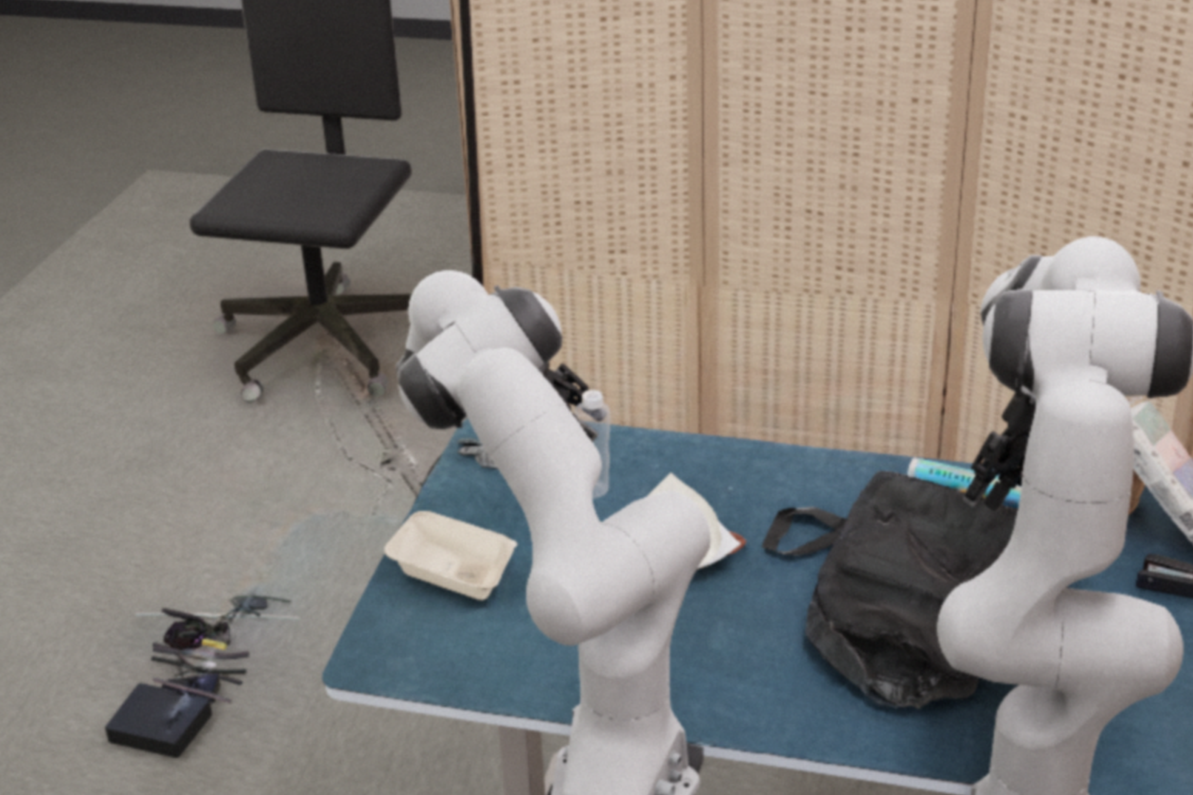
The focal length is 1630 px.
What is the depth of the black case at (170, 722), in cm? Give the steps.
Real size ≈ 17.2 cm
Endpoints: (117, 710), (200, 730)
Apparent size = √((200 - 117)² + (730 - 710)²) = 85 px
Depth = focal length × real size / apparent size = 1630 × 17.2 / 85 = 329.8 cm
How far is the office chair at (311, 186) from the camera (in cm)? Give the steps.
Real size ≈ 47.8 cm
Endpoints: (222, 186), (402, 186)
Apparent size = 402 - 222 = 180 px
Depth = focal length × real size / apparent size = 1630 × 47.8 / 180 = 432.9 cm
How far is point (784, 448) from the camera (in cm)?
272.1
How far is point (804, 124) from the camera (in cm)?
296.0
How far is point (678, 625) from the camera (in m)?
2.345
